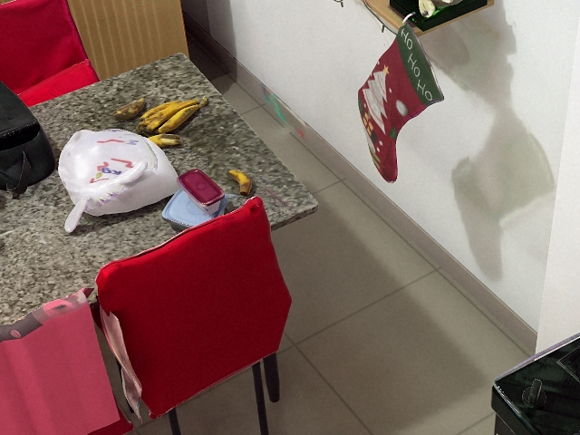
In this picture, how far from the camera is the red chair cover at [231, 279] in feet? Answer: 7.7 ft
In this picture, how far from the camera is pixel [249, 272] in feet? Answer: 7.8 ft
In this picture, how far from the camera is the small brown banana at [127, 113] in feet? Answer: 9.2 ft
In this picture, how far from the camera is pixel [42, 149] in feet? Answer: 8.6 ft
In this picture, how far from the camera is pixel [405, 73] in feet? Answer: 8.3 ft
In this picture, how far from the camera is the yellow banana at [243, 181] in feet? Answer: 8.4 ft
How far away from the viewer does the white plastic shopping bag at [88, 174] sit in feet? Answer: 8.2 ft
